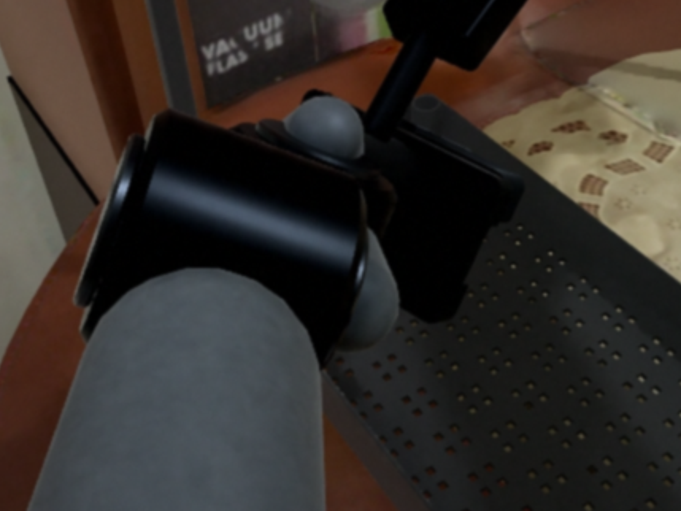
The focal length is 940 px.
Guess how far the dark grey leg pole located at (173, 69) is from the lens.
~436 millimetres.
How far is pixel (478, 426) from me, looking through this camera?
~422 millimetres.
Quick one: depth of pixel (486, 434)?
~419 millimetres.
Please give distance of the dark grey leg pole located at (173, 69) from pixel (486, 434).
~219 millimetres.
